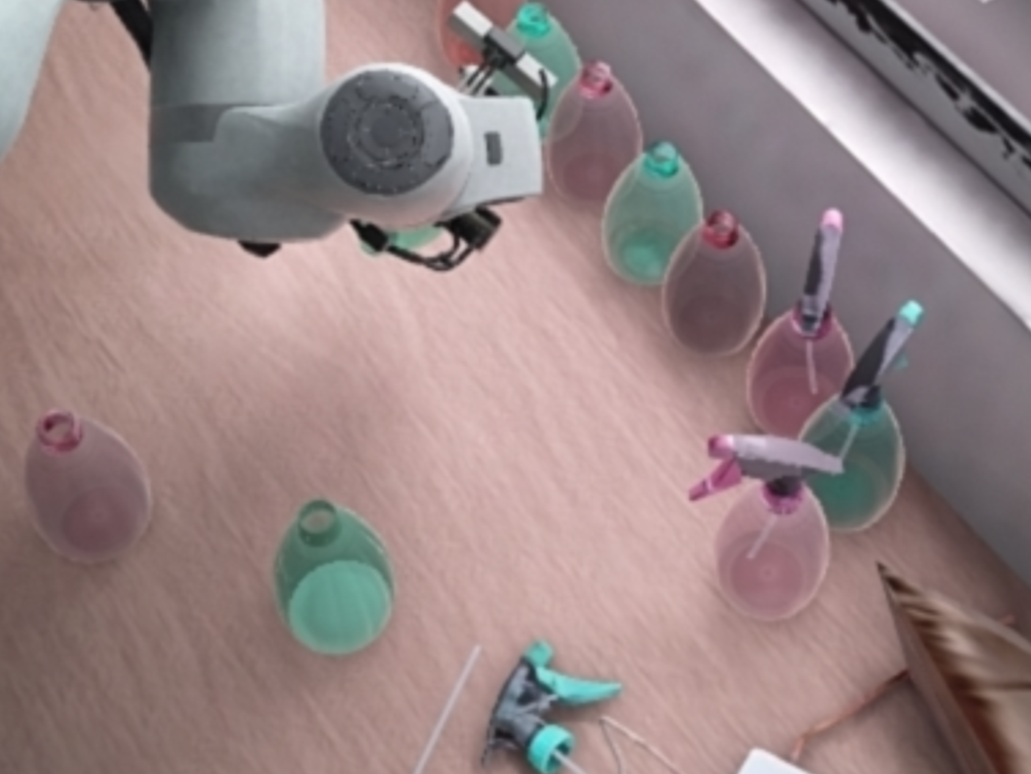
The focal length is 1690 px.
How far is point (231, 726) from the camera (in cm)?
116.3
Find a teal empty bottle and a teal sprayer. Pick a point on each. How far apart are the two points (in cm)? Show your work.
Teal empty bottle: pixel (318, 597), depth: about 113.0 cm
Teal sprayer: pixel (526, 682), depth: about 117.6 cm
Offset in the image plane: about 15.0 cm
Depth offset = 117.6 - 113.0 = 4.6 cm
Distance = sqrt(offset in the image plane^2 + depth offset^2) = sqrt(15.0^2 + 4.6^2) = 15.7 cm
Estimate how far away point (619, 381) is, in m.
1.355
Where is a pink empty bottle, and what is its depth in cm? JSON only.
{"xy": [578, 173], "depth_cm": 141.8}
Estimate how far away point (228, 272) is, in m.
1.395
